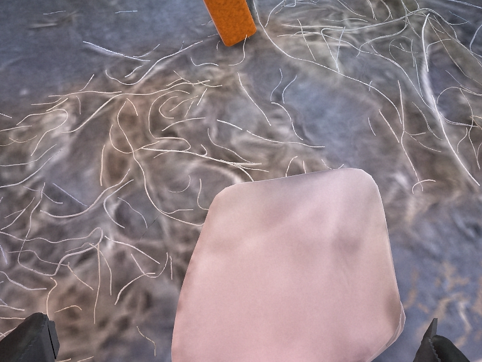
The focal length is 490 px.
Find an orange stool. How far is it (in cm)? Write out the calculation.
Position in the image: (233, 26)
Endpoints: (214, 24), (248, 8)
Apparent span = √((248 − 214)² + (24 − 8)²) = 38 px
Real span ≈ 3.2 cm
Distance from the camera = focal length × real span ÷ apparent span = 490 × 3.2 ÷ 38 = 41.3 cm
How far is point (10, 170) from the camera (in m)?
0.374
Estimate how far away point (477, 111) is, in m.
0.419
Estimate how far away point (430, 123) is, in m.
0.413
